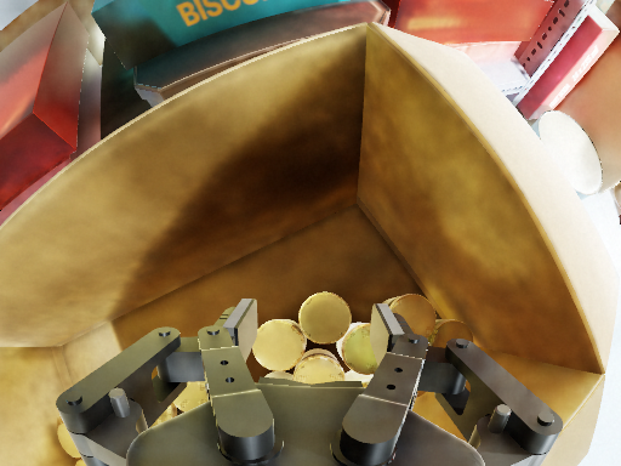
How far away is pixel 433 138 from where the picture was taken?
173 millimetres

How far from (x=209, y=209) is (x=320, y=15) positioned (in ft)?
0.619

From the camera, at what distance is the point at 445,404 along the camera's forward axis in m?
0.093

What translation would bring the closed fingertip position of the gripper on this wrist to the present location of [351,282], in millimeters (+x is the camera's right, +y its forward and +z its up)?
(47, 210, -14)

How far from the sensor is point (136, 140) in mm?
149

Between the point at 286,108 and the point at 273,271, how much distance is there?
0.714ft

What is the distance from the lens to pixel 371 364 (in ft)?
0.868

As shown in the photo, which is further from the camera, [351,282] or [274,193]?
[351,282]

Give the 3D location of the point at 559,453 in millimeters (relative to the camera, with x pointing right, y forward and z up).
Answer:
(150, 104, -133)

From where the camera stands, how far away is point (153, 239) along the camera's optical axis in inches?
9.43

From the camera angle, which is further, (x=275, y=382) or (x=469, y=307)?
(x=469, y=307)

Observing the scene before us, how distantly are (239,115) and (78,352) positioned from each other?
41.7 cm

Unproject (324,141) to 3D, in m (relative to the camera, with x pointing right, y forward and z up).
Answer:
(0.012, 0.246, 0.076)

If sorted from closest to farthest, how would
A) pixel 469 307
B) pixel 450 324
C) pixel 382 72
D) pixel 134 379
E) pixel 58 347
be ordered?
1. pixel 134 379
2. pixel 382 72
3. pixel 469 307
4. pixel 450 324
5. pixel 58 347

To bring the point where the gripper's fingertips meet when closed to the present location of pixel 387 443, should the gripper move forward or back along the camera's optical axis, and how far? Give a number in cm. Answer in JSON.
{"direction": "back", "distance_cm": 10.1}

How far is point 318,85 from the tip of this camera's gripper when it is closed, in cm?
14.9

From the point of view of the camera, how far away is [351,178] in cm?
32.7

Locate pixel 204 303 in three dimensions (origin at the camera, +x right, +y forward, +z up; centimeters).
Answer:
(-13.2, 35.4, -8.8)

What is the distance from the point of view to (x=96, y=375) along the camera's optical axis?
0.068m

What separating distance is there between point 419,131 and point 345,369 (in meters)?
0.273

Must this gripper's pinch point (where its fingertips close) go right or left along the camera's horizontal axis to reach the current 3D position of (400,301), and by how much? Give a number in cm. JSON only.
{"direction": "right", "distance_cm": 8.6}

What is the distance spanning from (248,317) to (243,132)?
122 millimetres

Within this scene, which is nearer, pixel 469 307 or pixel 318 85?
pixel 318 85

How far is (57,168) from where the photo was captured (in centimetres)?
23.7

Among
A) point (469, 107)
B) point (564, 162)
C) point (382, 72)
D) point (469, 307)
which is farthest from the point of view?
point (564, 162)

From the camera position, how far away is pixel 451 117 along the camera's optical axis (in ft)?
0.479

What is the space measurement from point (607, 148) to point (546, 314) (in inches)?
19.27
